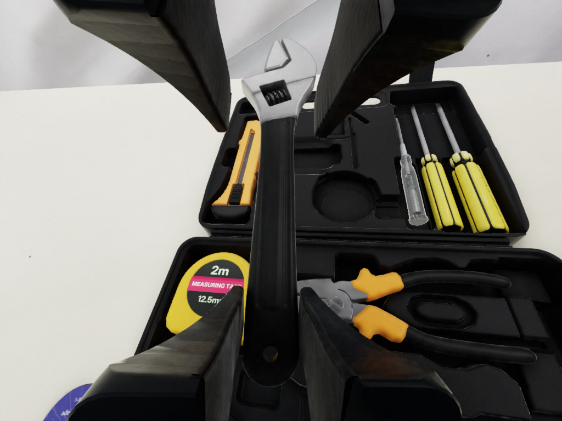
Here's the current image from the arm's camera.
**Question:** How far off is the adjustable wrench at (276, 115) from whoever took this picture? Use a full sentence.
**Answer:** The depth of the adjustable wrench at (276, 115) is 140 millimeters.

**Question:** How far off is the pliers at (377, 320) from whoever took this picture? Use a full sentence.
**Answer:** The depth of the pliers at (377, 320) is 152 millimeters.

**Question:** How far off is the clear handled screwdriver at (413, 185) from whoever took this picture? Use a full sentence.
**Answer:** The depth of the clear handled screwdriver at (413, 185) is 214 millimeters.

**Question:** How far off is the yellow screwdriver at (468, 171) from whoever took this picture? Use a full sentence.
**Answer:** The depth of the yellow screwdriver at (468, 171) is 216 millimeters.

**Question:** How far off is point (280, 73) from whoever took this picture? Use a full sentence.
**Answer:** The depth of point (280, 73) is 149 millimeters.

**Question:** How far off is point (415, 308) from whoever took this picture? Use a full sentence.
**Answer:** The depth of point (415, 308) is 161 millimeters.

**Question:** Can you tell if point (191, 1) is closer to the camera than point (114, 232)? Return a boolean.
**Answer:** True

